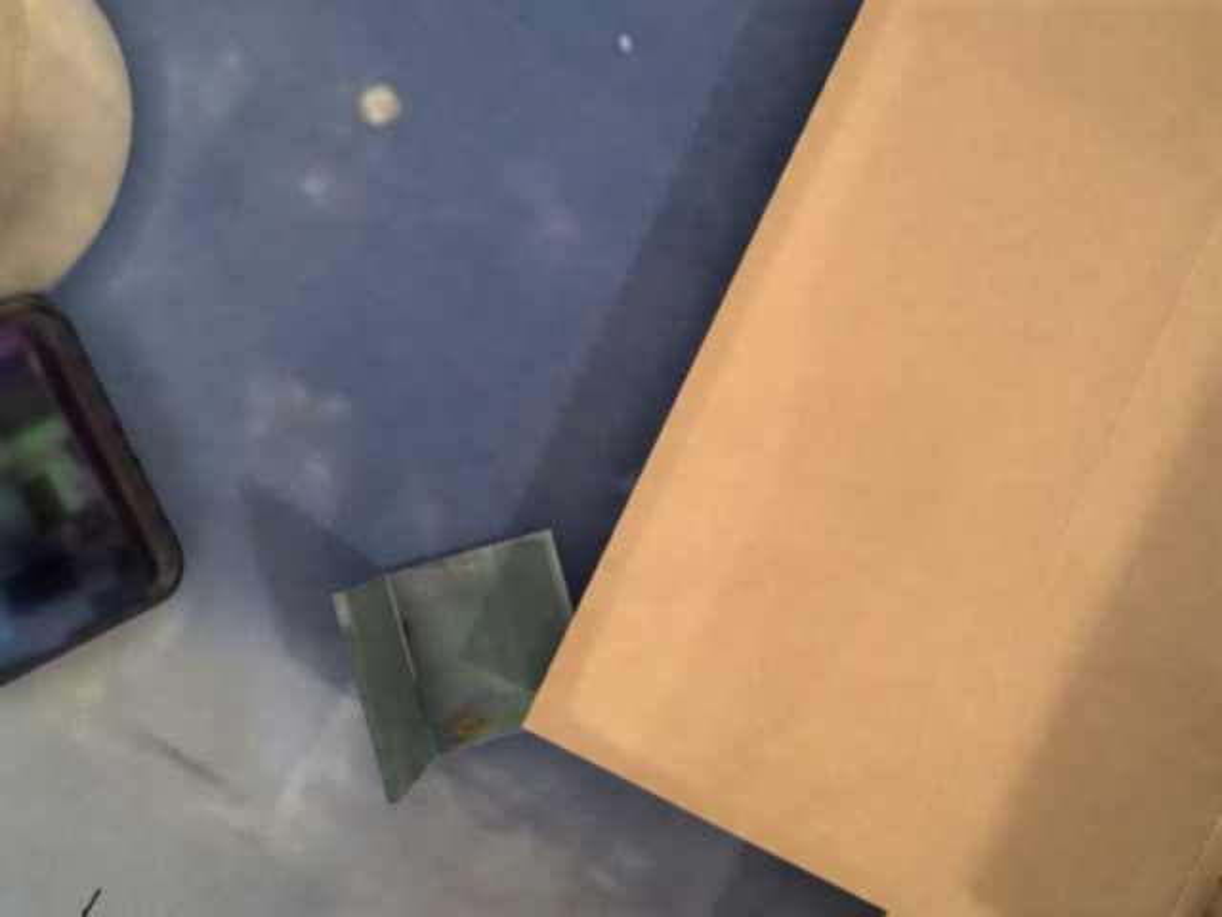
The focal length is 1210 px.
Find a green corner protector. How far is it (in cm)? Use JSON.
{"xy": [474, 675], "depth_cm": 29.0}
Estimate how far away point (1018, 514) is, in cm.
25.8
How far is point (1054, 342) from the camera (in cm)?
25.8
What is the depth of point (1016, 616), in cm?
25.7
